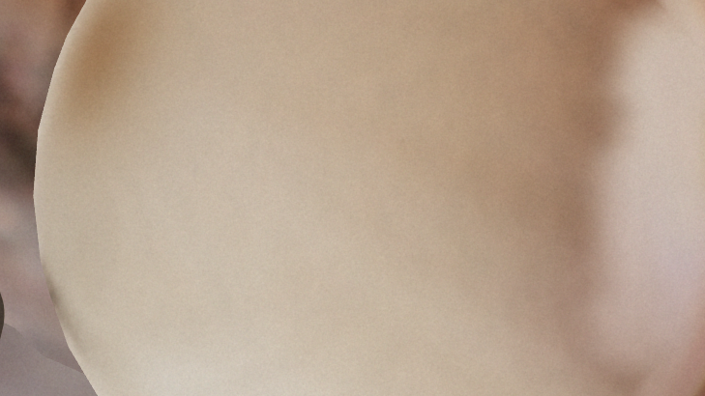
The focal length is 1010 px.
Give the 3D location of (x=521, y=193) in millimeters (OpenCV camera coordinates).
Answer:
(14, 0, 80)

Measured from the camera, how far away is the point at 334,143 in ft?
0.264

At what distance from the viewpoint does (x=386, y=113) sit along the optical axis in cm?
8.0

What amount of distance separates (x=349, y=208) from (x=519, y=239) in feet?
0.046

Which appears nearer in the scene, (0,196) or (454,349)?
(454,349)

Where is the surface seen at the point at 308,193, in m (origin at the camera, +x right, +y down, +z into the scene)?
(-0.003, 0.000, 0.081)

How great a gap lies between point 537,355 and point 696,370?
0.021 m

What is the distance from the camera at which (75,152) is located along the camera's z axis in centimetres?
9.4

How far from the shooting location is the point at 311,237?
8.1 centimetres

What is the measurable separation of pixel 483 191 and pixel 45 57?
0.097 meters

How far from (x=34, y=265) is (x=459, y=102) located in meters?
0.110

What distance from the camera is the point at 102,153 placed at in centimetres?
9.1

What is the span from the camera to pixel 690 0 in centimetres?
9.4

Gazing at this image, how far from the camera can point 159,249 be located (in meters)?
0.086

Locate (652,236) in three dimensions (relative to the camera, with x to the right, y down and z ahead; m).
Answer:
(0.025, 0.003, 0.084)

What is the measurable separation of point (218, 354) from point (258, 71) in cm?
2.4

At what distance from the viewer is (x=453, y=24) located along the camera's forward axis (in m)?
0.082

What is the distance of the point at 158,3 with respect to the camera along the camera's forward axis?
0.299 ft

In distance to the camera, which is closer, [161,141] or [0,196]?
[161,141]

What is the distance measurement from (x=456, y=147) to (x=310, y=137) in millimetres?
12
